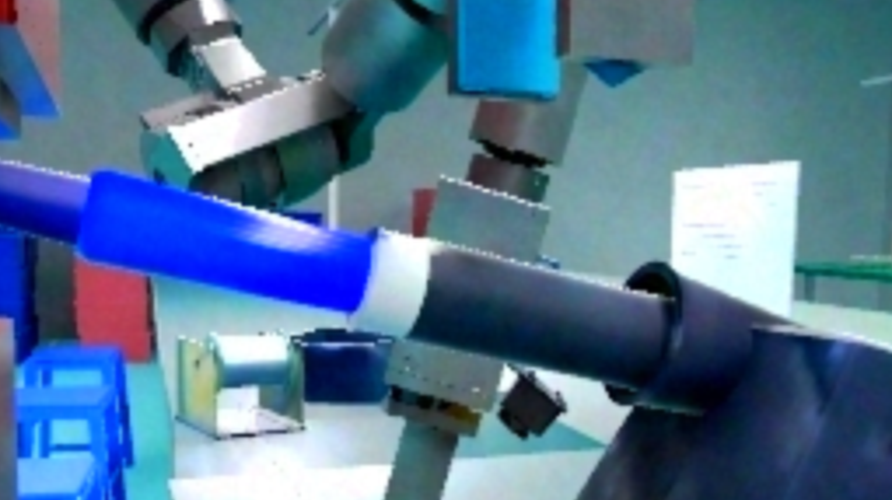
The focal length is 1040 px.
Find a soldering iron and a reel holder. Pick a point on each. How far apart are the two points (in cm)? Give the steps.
Soldering iron: at (404, 270), depth ≈ 17.7 cm
Reel holder: at (260, 351), depth ≈ 90.3 cm
Gap in the image plane ≈ 23.2 cm
Depth gap = 90.3 - 17.7 = 72.6 cm
Total distance = √(gap in the image plane² + depth gap²) = √(23.2² + 72.6²) = 76.2 cm
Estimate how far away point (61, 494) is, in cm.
174.3
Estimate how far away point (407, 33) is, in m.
0.504
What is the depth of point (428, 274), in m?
0.178
